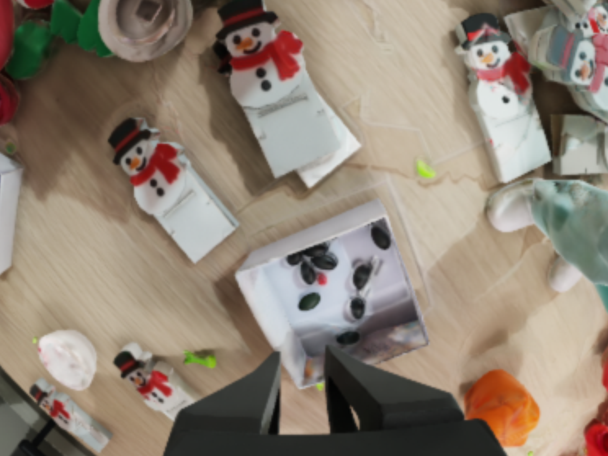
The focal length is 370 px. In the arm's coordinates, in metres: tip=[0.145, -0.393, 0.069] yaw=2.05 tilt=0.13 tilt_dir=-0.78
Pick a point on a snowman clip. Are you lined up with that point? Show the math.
Snowman clip: pixel (299, 134)
Going straight down, the gripper lands at: (309, 309)
Gap right in the image: about -0.005 m
Gap up in the image: about 0.088 m
Image right, in the arm's axes = (cos(yaw), sin(yaw)) = (cos(2.05), sin(2.05)) = (-0.461, 0.887)
Image up, in the arm's axes = (-sin(yaw), cos(yaw)) = (-0.887, -0.461)
Move = gap right * image right + gap up * image up = -0.005 * (-0.461, 0.887) + 0.088 * (-0.887, -0.461) = (-0.076, -0.045) m
Target = tip + move = (0.145, -0.393) + (-0.076, -0.045) = (0.069, -0.438) m
Length of the move = sqrt((-0.076)^2 + (-0.045)^2) = 0.088 m
Lined up (within 0.02 m)? 0.088 >= 0.02, so no
